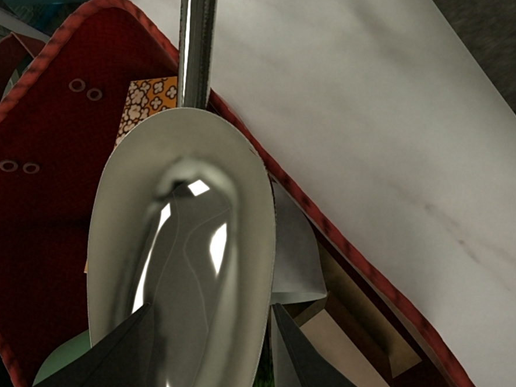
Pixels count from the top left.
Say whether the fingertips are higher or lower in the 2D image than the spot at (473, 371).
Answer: higher
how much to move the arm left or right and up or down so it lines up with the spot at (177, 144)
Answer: left: 2.8 centimeters, up: 6.5 centimeters
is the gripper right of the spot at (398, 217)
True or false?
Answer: false
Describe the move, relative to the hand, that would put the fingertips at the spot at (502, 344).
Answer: right: 22.4 centimeters, down: 9.1 centimeters, forward: 14.8 centimeters
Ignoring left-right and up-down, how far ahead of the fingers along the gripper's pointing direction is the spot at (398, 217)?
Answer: 18.3 centimeters
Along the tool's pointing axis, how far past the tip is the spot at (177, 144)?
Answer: 8.8 centimeters
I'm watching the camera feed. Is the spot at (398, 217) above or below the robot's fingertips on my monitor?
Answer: above
